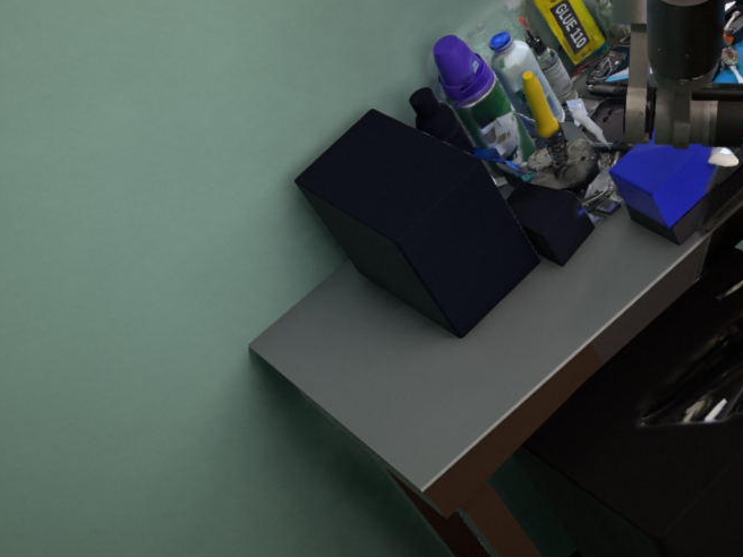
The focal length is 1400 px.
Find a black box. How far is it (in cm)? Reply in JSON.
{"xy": [460, 239], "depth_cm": 161.0}
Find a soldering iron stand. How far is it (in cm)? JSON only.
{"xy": [571, 171], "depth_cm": 171.3}
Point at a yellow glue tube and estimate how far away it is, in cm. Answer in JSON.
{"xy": [588, 36], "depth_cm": 185.2}
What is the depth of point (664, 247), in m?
1.599
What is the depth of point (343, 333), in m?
1.784
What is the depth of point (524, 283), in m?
1.676
